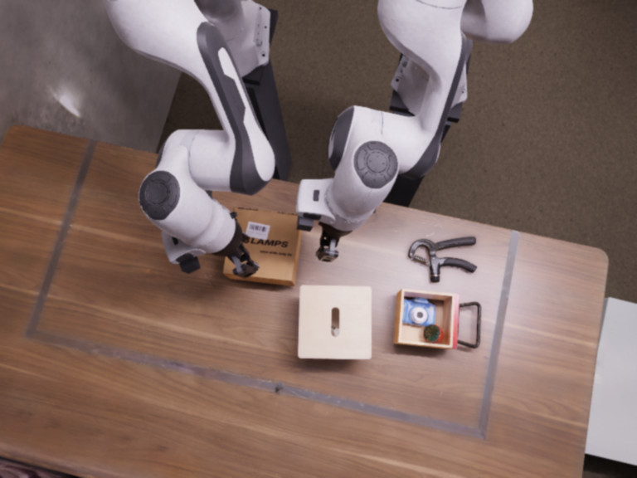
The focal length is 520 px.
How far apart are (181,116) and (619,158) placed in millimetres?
1841

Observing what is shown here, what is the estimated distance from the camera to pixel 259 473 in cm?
112.2

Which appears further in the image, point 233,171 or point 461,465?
point 461,465

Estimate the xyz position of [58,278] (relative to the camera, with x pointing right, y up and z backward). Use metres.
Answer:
(-0.608, -0.092, -1.224)

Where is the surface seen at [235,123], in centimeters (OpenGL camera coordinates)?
(-11.7, 16.5, -74.5)

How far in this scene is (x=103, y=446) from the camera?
3.747ft

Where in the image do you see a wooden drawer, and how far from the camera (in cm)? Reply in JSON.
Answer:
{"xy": [414, 332], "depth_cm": 117.4}

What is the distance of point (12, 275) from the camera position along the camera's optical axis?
1229 millimetres

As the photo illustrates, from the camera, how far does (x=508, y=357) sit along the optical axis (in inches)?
45.70

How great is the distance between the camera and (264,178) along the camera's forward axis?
802mm

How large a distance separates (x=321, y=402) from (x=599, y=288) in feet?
2.227

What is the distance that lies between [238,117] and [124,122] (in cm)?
131.3

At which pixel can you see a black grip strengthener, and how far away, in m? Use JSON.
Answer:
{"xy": [444, 245], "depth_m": 1.196}

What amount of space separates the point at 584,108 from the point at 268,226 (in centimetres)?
170.9

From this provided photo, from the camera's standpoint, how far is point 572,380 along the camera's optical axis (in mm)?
1147

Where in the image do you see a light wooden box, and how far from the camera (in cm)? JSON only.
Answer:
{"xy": [315, 328], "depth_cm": 107.5}

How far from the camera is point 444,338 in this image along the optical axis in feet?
3.730

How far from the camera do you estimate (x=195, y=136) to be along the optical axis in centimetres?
80.7

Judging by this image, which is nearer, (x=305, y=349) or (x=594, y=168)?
(x=305, y=349)

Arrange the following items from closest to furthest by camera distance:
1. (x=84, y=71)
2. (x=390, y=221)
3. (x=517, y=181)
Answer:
1. (x=390, y=221)
2. (x=84, y=71)
3. (x=517, y=181)
